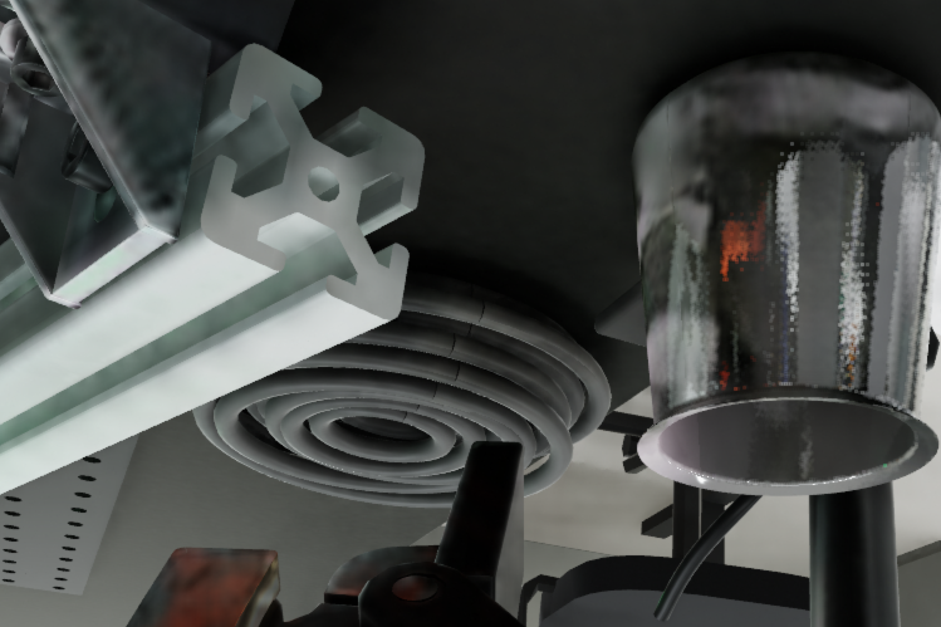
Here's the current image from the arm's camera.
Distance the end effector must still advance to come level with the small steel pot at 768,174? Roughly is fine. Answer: 4 cm
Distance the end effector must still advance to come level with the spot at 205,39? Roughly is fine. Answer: 4 cm
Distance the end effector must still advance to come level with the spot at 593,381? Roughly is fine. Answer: 14 cm
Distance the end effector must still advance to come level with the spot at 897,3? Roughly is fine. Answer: 5 cm
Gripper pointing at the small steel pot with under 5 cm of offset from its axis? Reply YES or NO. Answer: YES
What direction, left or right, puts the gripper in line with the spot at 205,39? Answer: Left
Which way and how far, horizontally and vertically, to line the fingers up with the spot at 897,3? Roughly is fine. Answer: Right 2 cm, up 7 cm
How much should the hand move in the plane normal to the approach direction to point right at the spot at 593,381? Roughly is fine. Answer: Left 4 cm, down 4 cm
